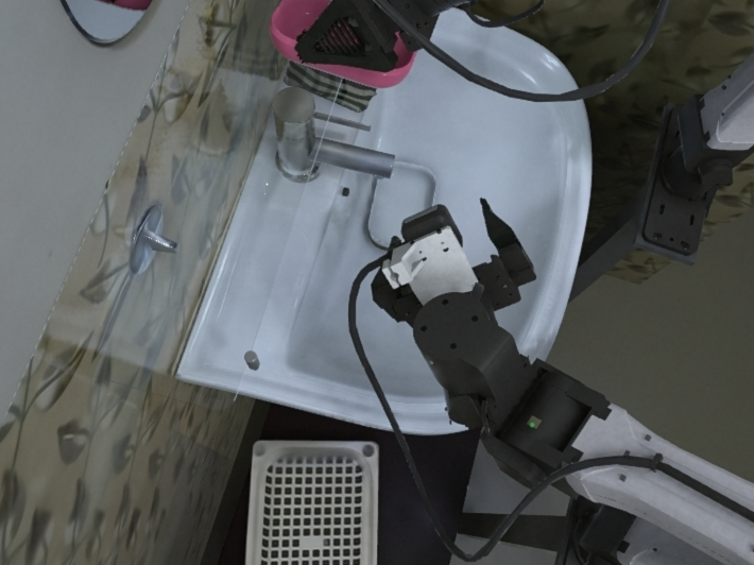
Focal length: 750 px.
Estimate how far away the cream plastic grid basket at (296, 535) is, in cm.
99.8
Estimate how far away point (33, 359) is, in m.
0.451
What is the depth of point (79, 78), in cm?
40.5
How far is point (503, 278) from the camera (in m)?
0.650
